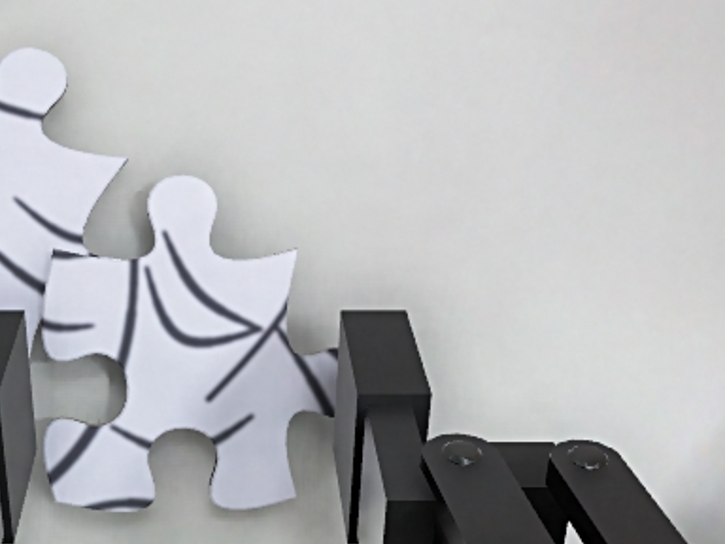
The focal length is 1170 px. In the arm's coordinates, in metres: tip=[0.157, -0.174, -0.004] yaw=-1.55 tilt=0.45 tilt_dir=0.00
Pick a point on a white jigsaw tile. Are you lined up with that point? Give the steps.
White jigsaw tile: pixel (189, 299)
Going straight down, the gripper lands at: (186, 379)
Gap right in the picture ~ 0.001 m
Gap up in the picture ~ 0.009 m
Picture right, in the arm's axes = (cos(yaw), sin(yaw)) = (cos(-1.55), sin(-1.55)) = (0.021, -1.000)
Picture up, in the arm's axes = (-sin(yaw), cos(yaw)) = (1.000, 0.021)
Move = gap right * picture right + gap up * picture up = 0.001 * (0.021, -1.000) + 0.009 * (1.000, 0.021) = (0.009, -0.001) m
Goal = tip + move = (0.157, -0.174) + (0.009, -0.001) = (0.166, -0.175) m
Length of the move = sqrt(0.009**2 + (-0.001)**2) = 0.009 m
Lined up (within 0.02 m)? 0.009 < 0.02, so yes
